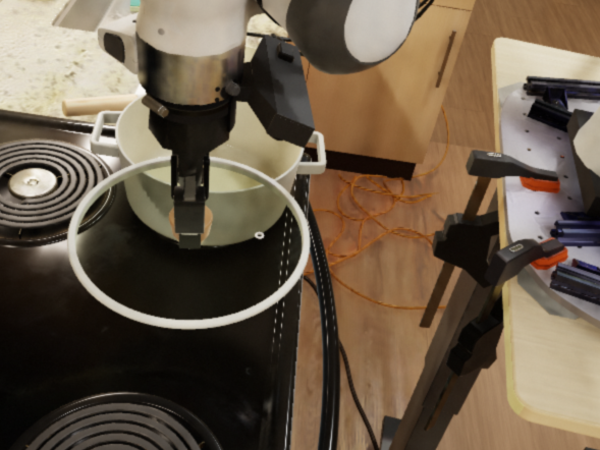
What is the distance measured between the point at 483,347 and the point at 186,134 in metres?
0.368

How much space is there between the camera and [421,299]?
84.71 inches

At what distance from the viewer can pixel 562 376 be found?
1.937 ft

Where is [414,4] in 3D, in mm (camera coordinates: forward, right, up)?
(498, 82, 159)

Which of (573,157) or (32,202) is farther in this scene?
(32,202)

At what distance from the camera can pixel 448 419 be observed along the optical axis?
4.108 feet

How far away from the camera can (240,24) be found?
21.43 inches

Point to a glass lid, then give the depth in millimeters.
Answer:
[247,227], 730 millimeters

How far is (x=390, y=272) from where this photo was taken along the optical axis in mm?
2222

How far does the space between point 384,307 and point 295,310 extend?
1.290 m

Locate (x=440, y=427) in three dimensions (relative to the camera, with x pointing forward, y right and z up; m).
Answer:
(1.271, 0.257, -0.370)

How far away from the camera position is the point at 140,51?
548mm

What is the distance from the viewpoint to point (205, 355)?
0.792m

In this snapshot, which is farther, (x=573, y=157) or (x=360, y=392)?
(x=360, y=392)

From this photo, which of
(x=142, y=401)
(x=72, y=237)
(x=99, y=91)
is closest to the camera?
(x=72, y=237)

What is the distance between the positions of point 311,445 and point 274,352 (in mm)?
1013

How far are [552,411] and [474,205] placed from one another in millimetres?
288

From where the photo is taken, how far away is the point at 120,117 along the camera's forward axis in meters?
0.901
